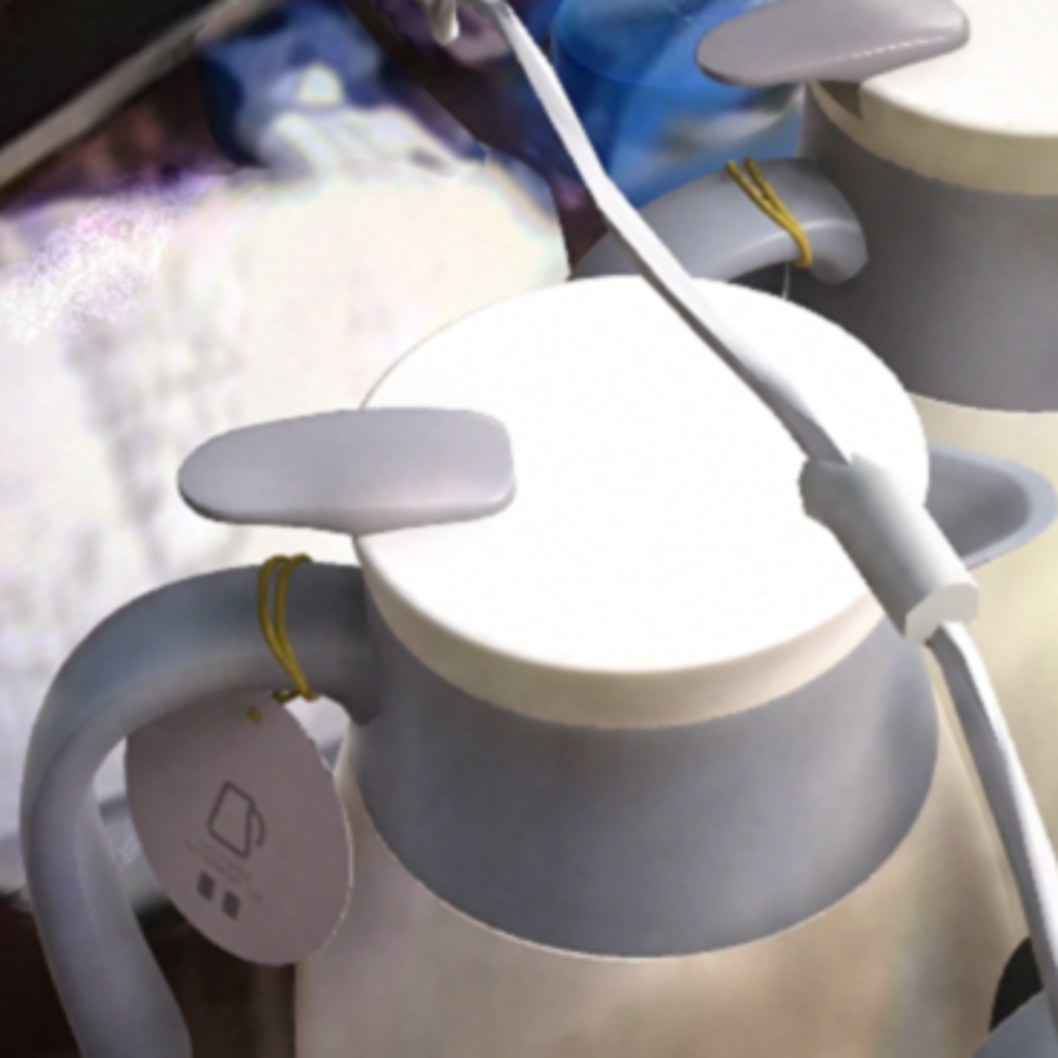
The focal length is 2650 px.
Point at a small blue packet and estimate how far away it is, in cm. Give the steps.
Location: (276, 84)
Endpoints: (269, 168), (386, 54)
Size in the image = √((386 − 269)² + (168 − 54)²) = 163 px
Actual size ≈ 5.7 cm
Depth = focal length × actual size / size in the image = 2650 × 5.7 / 163 = 92.7 cm
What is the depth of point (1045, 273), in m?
0.481
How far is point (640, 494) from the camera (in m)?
0.398
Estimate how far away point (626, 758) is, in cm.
38.8
